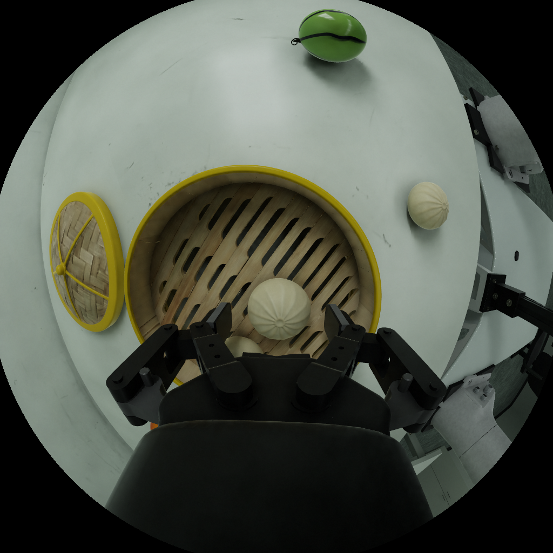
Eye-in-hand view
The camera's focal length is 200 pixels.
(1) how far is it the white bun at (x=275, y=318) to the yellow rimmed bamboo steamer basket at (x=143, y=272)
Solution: About 13.4 cm.
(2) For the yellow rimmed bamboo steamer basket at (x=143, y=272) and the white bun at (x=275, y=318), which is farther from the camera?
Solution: The yellow rimmed bamboo steamer basket.
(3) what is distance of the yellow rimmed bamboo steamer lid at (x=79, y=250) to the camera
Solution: About 16.8 cm.
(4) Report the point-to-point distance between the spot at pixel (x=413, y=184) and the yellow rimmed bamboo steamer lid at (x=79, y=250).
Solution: About 42.0 cm.
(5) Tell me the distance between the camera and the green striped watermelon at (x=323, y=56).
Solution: About 11.5 cm.
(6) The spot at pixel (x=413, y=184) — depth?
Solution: About 16.9 cm.
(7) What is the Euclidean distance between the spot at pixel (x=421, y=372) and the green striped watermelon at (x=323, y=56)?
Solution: About 28.3 cm.
